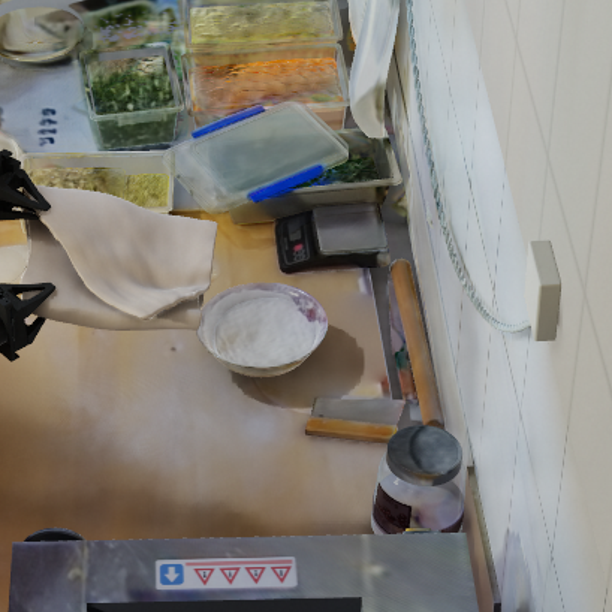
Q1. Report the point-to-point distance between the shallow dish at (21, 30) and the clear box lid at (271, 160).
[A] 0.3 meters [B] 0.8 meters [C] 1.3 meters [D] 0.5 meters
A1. B

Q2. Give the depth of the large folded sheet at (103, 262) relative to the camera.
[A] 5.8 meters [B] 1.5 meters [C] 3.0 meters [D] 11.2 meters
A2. C

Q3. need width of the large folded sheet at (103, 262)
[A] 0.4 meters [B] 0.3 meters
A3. B

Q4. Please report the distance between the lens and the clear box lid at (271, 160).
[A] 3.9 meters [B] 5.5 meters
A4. A

